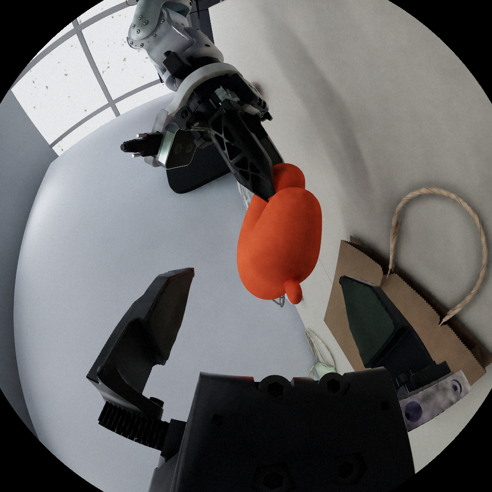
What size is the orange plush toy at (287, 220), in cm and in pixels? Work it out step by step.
Actual size ≈ 9.4 cm
Endpoints: (257, 297), (305, 178)
Size in pixels = √((305 − 257)² + (297 − 178)²) = 128 px
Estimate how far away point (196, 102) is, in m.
0.114
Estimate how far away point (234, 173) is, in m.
0.134
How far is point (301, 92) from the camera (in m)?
0.184
